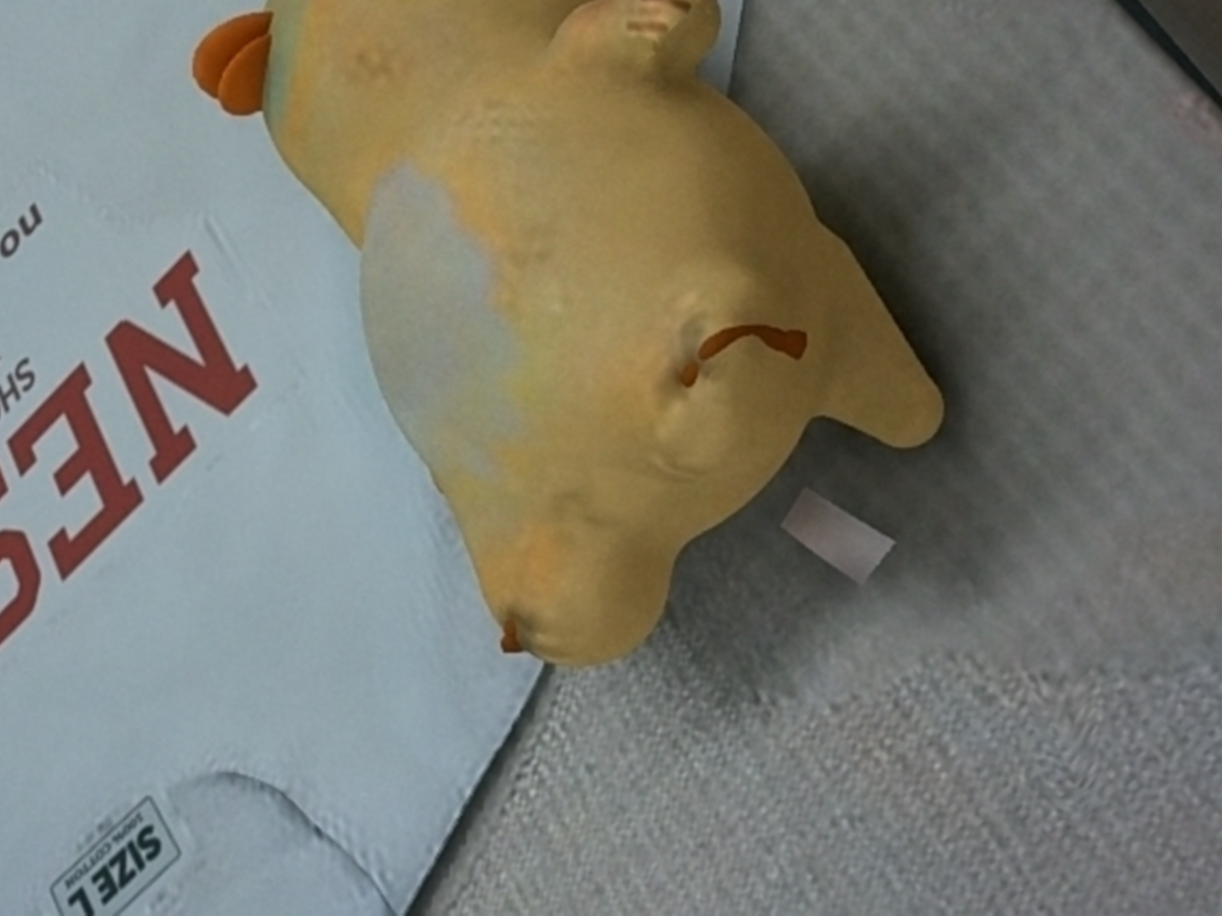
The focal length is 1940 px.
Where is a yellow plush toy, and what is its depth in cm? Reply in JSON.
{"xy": [418, 48], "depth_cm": 45.5}
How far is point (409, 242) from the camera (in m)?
0.42
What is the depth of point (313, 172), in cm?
48.1
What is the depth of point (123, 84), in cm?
65.6
